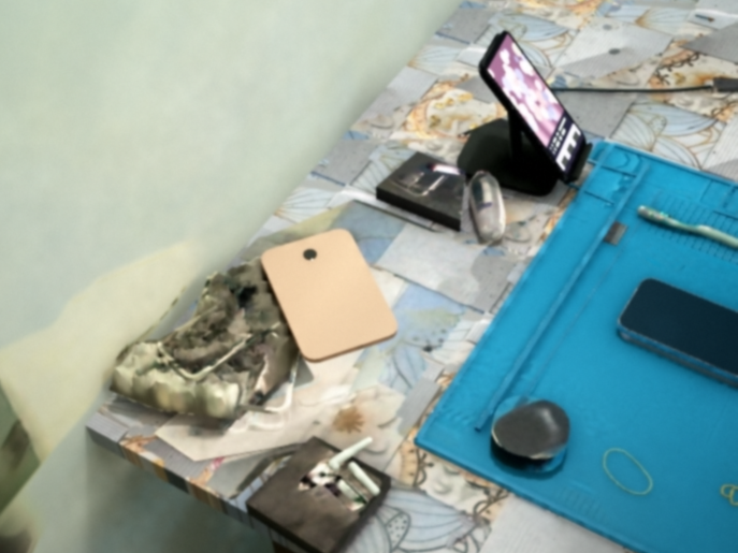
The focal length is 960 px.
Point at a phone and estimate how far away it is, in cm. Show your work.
Position in the image: (563, 159)
Edge pixels: (488, 46), (577, 164)
Apparent size = √((577 - 488)² + (164 - 46)²) = 148 px
True size ≈ 16.4 cm
Depth = focal length × true size / apparent size = 960 × 16.4 / 148 = 106.4 cm
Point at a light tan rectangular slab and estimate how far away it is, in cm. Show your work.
Position in the image: (312, 276)
Edge pixels: (283, 314), (372, 275)
Apparent size = √((372 - 283)² + (314 - 275)²) = 97 px
True size ≈ 9.7 cm
Depth = focal length × true size / apparent size = 960 × 9.7 / 97 = 96.0 cm
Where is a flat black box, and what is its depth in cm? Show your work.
Position in the image: (433, 197)
Edge pixels: (391, 172), (462, 201)
Apparent size = √((462 - 391)² + (201 - 172)²) = 77 px
True size ≈ 9.0 cm
Depth = focal length × true size / apparent size = 960 × 9.0 / 77 = 112.2 cm
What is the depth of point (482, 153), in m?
1.104
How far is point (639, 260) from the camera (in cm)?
100.2
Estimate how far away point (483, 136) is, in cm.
112.0
